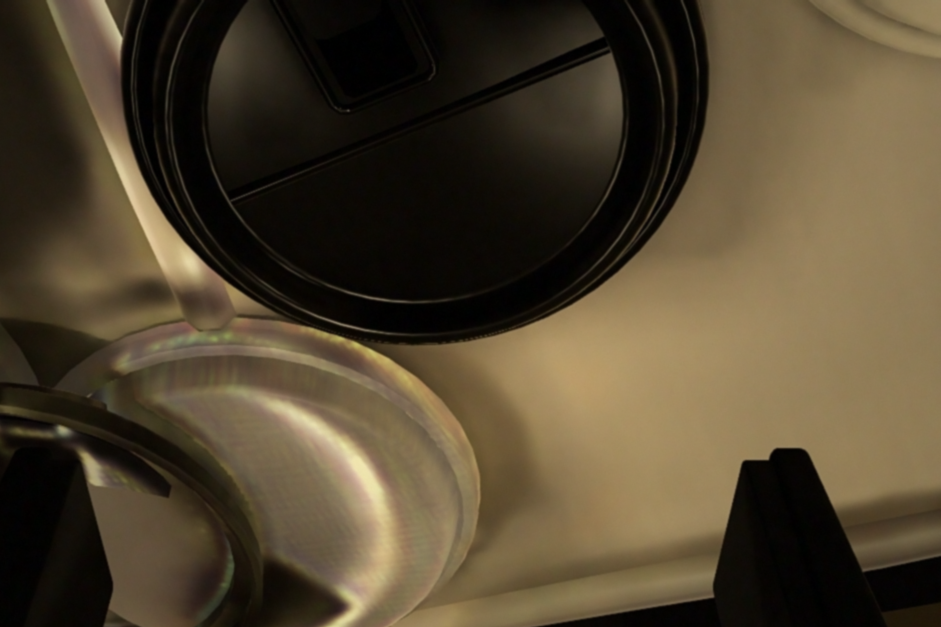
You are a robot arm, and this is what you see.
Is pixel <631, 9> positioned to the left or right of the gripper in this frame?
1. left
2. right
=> 2.
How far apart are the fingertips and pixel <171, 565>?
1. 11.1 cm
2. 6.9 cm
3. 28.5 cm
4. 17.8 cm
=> 1.
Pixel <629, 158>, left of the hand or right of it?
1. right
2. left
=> 1.
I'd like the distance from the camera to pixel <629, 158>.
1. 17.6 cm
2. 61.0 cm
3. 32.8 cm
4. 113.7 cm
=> 1.
